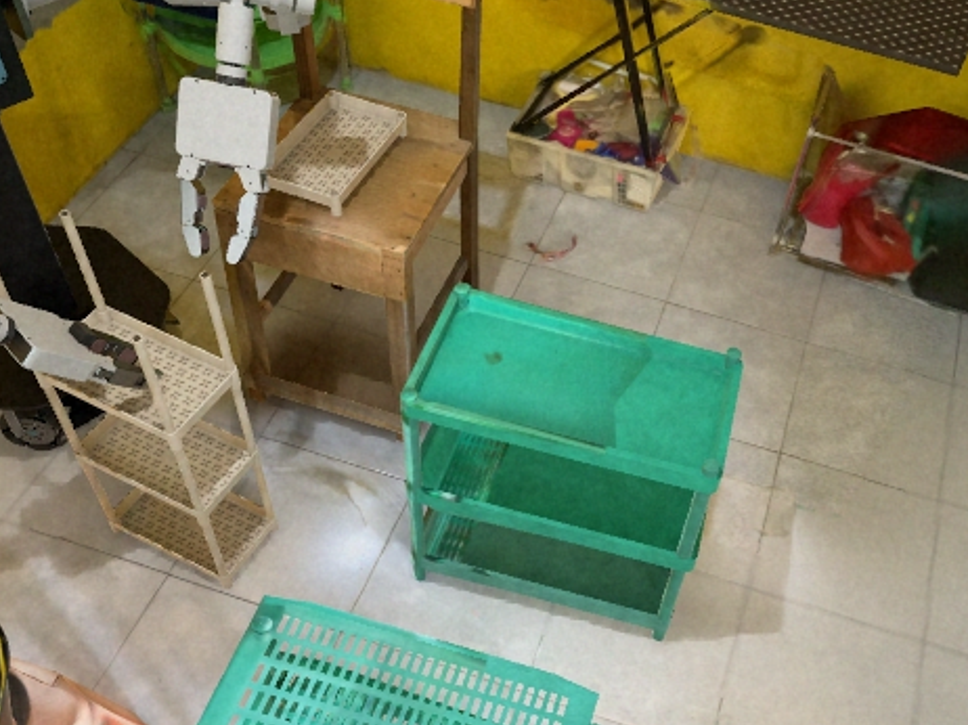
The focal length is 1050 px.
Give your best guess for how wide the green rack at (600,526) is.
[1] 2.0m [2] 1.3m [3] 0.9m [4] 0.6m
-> [4] 0.6m
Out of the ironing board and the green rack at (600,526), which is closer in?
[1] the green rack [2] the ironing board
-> [1] the green rack
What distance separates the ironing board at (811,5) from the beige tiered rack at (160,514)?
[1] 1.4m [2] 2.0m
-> [2] 2.0m
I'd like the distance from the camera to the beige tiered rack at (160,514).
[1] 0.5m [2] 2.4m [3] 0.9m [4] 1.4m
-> [2] 2.4m
